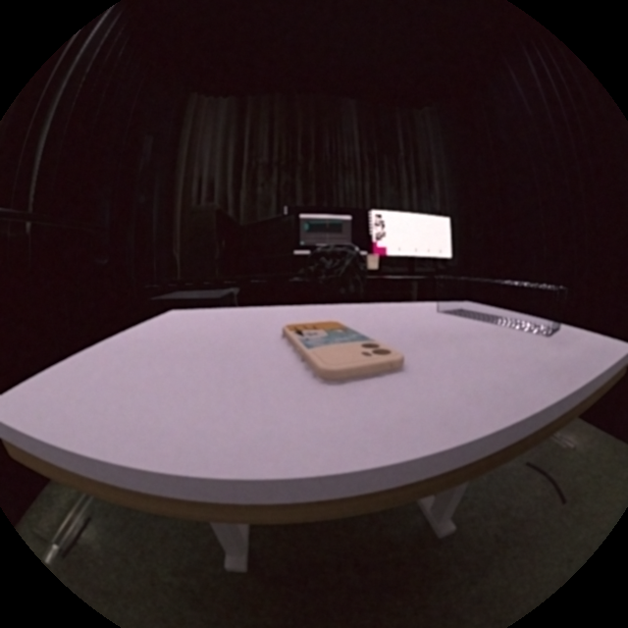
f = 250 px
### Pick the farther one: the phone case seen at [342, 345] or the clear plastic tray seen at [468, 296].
clear plastic tray

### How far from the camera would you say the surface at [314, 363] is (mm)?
201

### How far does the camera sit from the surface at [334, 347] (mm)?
231

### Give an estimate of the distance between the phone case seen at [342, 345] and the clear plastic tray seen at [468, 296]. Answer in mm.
302

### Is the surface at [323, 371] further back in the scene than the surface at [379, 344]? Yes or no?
No.

